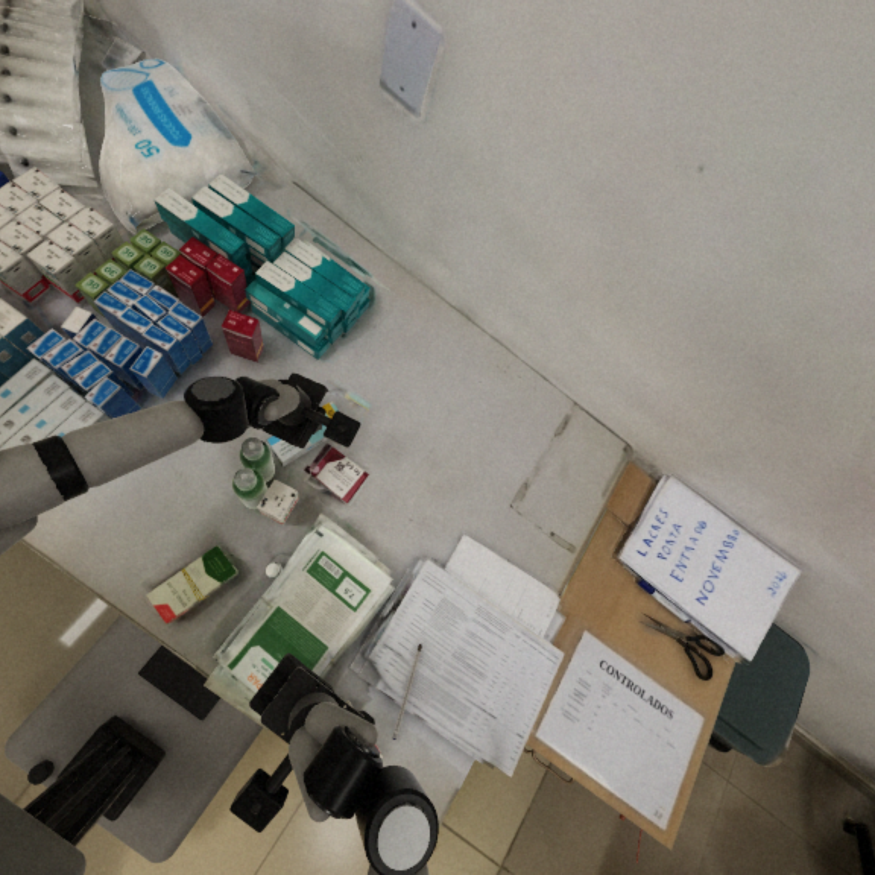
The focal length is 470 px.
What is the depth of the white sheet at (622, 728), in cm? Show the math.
Physical size ≈ 29.7 cm
Endpoints: (560, 682), (684, 774)
Size in pixels = √((684 − 560)² + (774 − 682)²) = 154 px
Depth = focal length × physical size ÷ size in pixels = 470 × 29.7 ÷ 154 = 90.6 cm
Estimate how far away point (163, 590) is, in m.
0.688
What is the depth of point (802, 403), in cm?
70.6
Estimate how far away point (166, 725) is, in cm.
115.0
